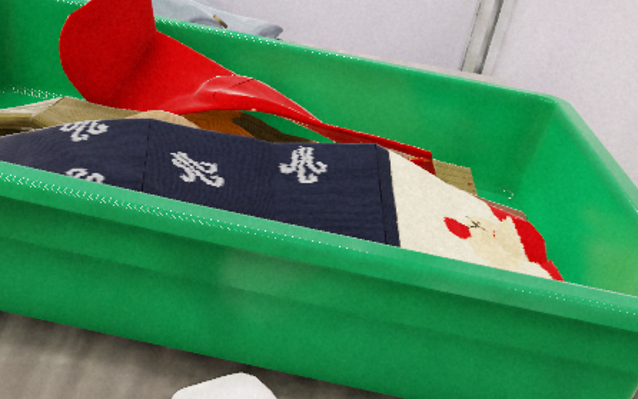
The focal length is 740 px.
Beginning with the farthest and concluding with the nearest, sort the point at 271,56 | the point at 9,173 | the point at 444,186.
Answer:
the point at 271,56
the point at 444,186
the point at 9,173

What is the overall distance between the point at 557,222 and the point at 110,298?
0.23m

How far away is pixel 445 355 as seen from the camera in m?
0.26

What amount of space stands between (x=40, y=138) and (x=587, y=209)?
24.8cm

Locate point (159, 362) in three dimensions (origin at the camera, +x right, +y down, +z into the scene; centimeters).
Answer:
(-5.7, 5.8, 26.2)

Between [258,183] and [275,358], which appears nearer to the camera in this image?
[275,358]

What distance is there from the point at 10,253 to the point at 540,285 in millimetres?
177

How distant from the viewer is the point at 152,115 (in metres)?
0.34

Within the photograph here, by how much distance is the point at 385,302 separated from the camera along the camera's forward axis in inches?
9.69

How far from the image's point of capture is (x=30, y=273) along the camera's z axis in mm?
256

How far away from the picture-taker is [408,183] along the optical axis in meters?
0.34

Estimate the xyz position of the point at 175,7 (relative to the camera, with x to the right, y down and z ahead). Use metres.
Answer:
(-0.113, -0.151, 0.571)

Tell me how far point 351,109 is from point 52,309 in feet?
0.78

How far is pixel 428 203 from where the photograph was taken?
33.4 cm

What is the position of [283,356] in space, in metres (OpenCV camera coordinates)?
(-0.013, 0.056, 0.264)

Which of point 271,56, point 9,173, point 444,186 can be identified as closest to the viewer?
point 9,173

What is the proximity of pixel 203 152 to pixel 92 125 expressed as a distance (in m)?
0.05

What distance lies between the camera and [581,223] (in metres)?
0.35

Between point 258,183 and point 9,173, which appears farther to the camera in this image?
point 258,183

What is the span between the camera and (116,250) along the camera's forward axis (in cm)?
24.5

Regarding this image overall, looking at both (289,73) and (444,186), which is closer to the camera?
(444,186)

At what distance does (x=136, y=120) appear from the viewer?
319 millimetres

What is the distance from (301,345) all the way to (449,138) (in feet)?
0.75
